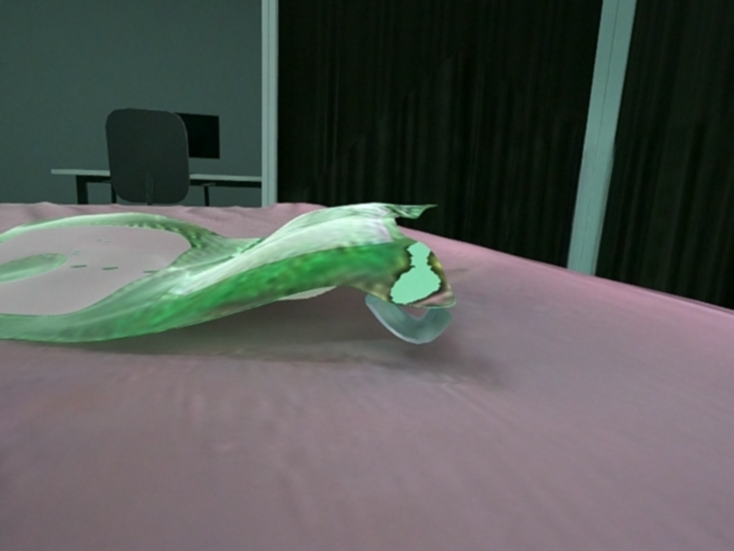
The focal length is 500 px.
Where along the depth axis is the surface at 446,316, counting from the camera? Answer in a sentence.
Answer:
The camera is 4.8 in from the surface at 446,316.
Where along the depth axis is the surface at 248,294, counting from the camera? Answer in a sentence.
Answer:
The camera is 5.1 in from the surface at 248,294.
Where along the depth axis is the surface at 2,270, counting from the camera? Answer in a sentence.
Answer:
The camera is 7.8 in from the surface at 2,270.
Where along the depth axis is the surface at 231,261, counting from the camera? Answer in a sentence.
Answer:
The camera is 6.0 in from the surface at 231,261.
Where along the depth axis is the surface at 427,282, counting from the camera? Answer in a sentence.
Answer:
The camera is 4.8 in from the surface at 427,282.
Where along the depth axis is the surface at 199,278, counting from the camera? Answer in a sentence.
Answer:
The camera is 5.9 in from the surface at 199,278.
